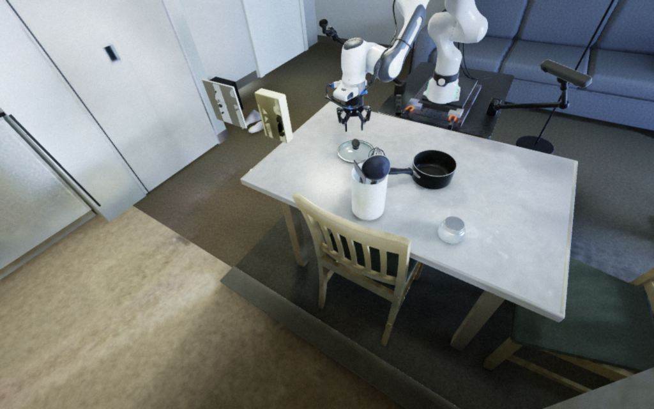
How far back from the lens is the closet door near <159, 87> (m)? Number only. 2.16
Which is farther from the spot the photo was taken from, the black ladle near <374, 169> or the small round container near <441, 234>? small round container
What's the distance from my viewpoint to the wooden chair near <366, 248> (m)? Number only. 1.00
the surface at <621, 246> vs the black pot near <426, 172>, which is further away surface at <621, 246>
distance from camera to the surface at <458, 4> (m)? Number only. 1.17
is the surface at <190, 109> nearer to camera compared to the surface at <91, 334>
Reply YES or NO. NO.
